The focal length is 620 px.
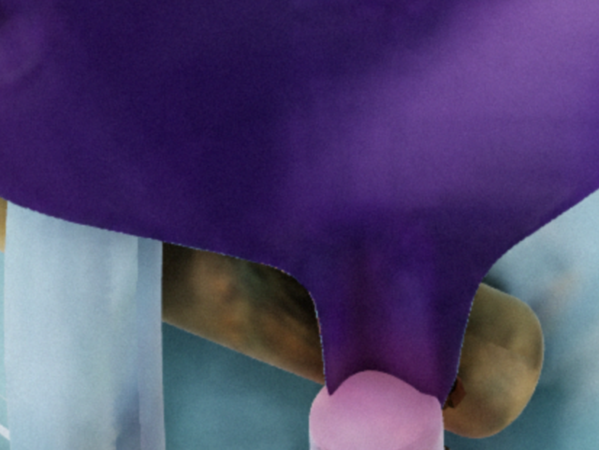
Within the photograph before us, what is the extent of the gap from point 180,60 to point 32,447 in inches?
1.67

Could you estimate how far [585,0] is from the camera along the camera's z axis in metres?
0.046

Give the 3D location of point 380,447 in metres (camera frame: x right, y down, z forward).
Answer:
(0.009, 0.024, 0.064)

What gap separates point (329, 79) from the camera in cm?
5.1

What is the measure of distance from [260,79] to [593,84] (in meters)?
0.030

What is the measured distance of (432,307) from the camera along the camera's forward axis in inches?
2.46

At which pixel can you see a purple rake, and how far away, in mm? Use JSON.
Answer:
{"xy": [293, 109], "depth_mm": 52}

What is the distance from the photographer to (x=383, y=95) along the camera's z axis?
0.052 metres

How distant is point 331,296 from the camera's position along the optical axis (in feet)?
0.210

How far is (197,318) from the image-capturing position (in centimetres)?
7.5

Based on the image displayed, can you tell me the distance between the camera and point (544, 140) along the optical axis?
0.179ft

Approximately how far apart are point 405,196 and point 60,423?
41 mm

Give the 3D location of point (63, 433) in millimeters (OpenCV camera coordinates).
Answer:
(-25, 20, 58)

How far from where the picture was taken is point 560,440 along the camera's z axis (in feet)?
0.352
